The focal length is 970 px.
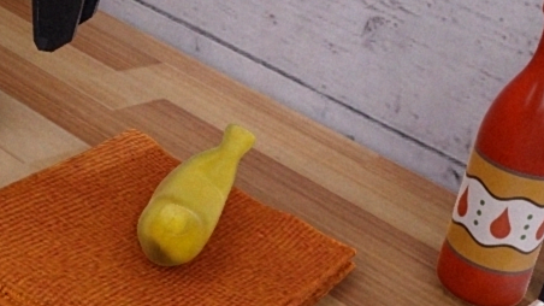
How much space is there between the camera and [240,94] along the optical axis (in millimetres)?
461

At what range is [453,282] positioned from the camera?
1.092 ft

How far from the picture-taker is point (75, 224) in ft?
1.028

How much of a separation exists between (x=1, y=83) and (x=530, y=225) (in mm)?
231

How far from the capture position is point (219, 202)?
31.6 centimetres

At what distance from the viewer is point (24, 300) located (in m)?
0.277

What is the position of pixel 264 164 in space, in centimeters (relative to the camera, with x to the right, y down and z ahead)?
(-0.3, 0.5, 40.1)

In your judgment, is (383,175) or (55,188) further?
(383,175)

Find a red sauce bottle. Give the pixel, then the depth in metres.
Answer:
[501,213], 0.315 metres

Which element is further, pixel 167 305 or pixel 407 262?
pixel 407 262

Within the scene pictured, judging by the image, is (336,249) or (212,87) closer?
(336,249)

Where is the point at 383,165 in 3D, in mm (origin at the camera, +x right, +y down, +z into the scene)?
(49, 6, 422)

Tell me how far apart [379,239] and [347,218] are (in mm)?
16

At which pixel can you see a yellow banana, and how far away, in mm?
(166, 241), 286 mm

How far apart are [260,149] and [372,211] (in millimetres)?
59

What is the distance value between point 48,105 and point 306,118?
4.54 inches

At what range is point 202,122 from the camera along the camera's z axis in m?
0.425

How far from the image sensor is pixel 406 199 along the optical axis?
397 mm

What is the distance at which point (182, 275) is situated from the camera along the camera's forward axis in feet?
0.980
